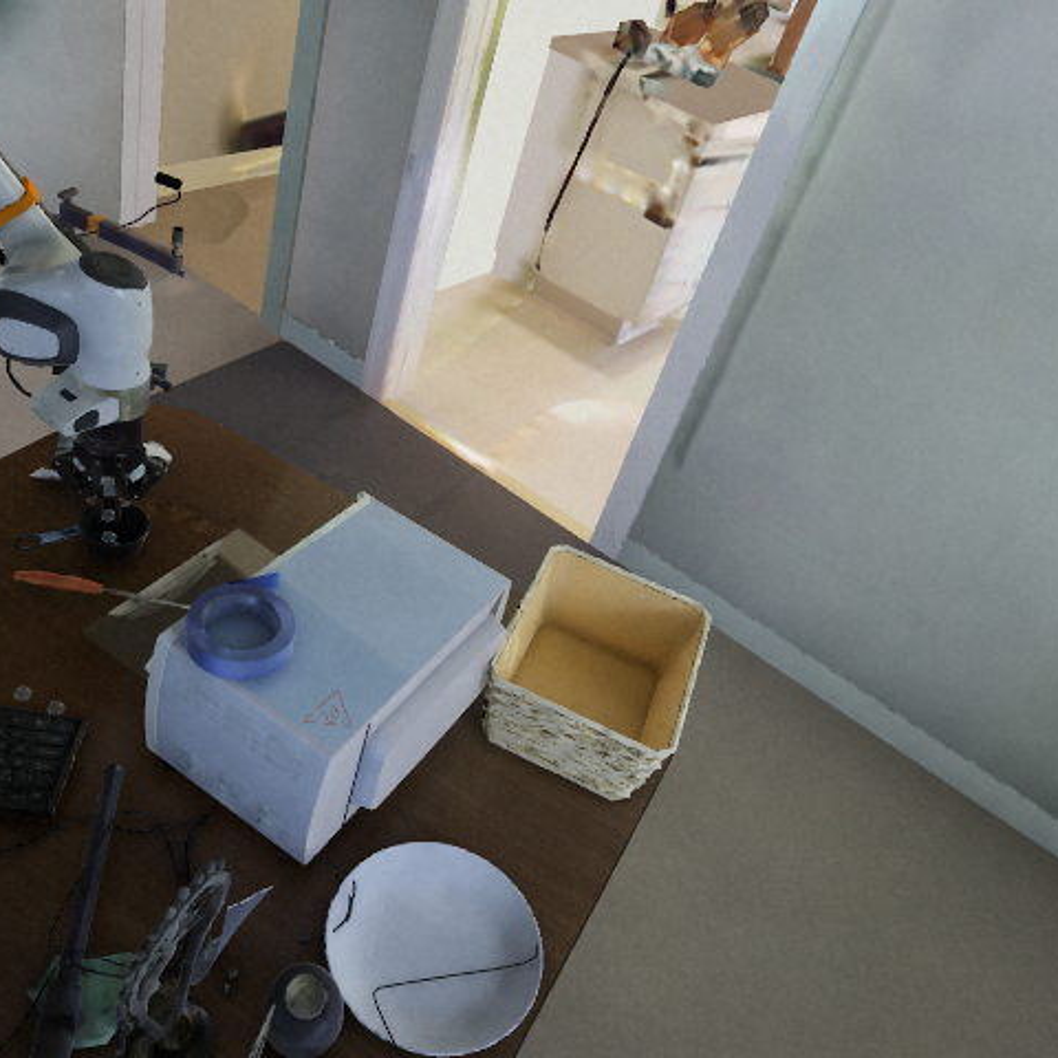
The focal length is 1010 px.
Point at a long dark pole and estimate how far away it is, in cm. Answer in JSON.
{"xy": [109, 785], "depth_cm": 102.7}
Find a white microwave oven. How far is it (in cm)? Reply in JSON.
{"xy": [364, 607], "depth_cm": 110.3}
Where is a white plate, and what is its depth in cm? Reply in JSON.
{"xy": [422, 942], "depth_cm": 103.5}
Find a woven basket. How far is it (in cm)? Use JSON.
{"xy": [567, 664], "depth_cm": 139.7}
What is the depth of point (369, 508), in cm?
123.5
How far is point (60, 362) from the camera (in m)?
1.091
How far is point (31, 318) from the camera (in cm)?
105.4
